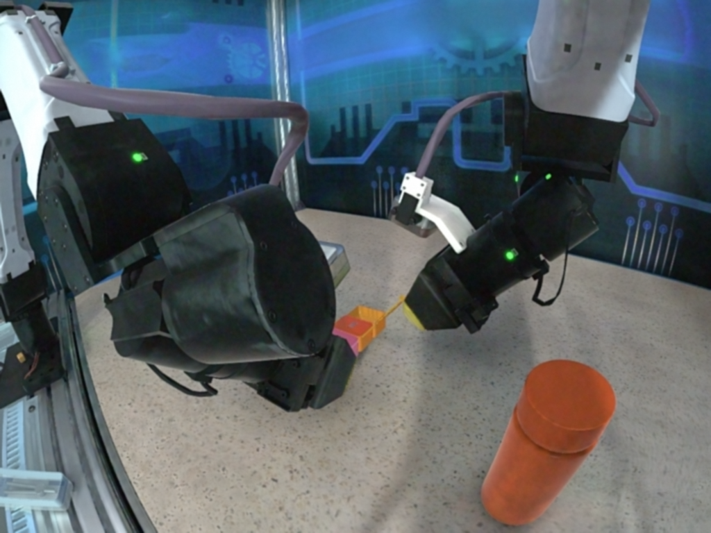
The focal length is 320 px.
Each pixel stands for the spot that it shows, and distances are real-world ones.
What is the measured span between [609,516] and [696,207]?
1.878ft

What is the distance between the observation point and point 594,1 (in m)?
0.074

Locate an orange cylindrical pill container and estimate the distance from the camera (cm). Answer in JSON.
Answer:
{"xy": [530, 484], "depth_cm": 12.6}

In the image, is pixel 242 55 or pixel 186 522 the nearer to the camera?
pixel 186 522

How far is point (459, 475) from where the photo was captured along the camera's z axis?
0.194m

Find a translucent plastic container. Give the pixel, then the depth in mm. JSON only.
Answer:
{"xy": [57, 481], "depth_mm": 140}

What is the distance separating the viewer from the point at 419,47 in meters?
0.601

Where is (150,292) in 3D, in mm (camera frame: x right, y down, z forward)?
(-90, 11, 123)

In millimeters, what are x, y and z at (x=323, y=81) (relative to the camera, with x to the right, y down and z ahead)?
(-88, -515, 799)

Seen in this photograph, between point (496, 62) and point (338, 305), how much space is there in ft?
1.823

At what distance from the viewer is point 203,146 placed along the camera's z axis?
758 mm

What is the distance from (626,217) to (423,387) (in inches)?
20.57

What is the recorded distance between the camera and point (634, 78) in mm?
102

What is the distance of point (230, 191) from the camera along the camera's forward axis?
2.827ft

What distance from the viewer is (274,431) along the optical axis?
9.61 inches

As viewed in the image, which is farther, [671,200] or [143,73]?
[143,73]

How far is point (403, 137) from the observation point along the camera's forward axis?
0.717m

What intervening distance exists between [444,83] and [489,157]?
7.42 inches
